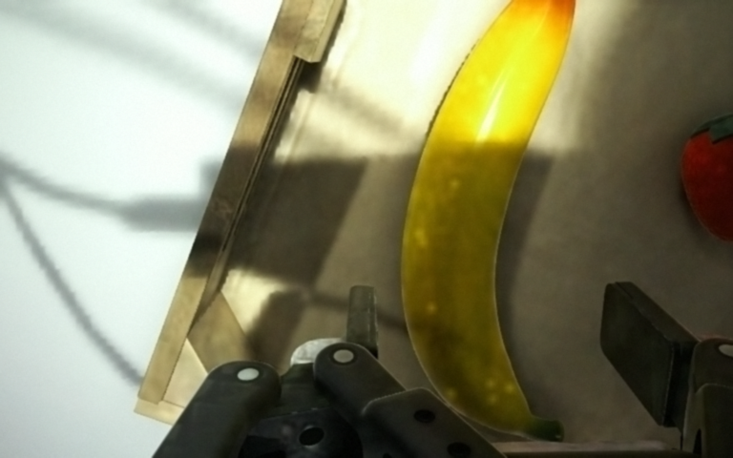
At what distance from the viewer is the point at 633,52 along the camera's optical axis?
0.222 metres

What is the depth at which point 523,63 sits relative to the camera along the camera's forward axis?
7.52 inches

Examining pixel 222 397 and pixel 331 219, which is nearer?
pixel 222 397

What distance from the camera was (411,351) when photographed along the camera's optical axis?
25.7 cm

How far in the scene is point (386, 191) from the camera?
0.773 ft

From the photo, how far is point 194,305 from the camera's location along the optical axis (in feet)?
0.643

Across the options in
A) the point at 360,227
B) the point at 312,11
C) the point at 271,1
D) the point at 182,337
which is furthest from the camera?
the point at 360,227

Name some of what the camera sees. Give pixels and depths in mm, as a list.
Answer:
- yellow banana [456,287]: 208 mm

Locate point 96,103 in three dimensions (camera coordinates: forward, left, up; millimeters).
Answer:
(230, 107, 50)

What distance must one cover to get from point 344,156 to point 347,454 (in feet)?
0.448

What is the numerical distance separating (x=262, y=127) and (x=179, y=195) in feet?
0.256

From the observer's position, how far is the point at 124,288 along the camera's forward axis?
0.827 feet

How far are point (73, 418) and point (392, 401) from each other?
0.234 m

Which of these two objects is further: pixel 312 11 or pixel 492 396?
pixel 492 396

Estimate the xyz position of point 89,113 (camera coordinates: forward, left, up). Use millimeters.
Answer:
(231, 110, 46)

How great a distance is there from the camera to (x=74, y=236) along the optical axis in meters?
0.245

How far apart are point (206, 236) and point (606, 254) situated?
6.45 inches

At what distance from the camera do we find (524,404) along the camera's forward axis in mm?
234
